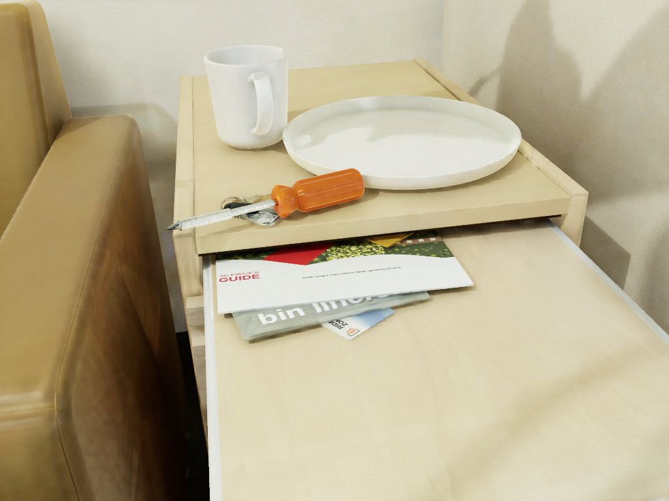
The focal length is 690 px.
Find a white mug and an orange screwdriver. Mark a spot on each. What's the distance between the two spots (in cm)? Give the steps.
White mug: at (232, 84), depth ≈ 73.6 cm
Orange screwdriver: at (347, 185), depth ≈ 64.4 cm
Gap across the image ≈ 16.8 cm
Depth gap = 73.6 − 64.4 = 9.2 cm
Distance = √(gap across the image² + depth gap²) = √(16.8² + 9.2²) = 19.2 cm
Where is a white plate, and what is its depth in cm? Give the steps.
Location: (453, 142)
Edge pixels: (283, 142), (520, 142)
Size in pixels = 520 − 283 = 237 px
True size ≈ 26.2 cm
Depth = focal length × true size / size in pixels = 690 × 26.2 / 237 = 76.3 cm
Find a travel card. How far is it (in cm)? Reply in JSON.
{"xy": [355, 327], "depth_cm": 53.8}
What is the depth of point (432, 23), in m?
1.296
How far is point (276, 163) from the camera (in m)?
0.752
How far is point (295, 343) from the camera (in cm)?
52.6
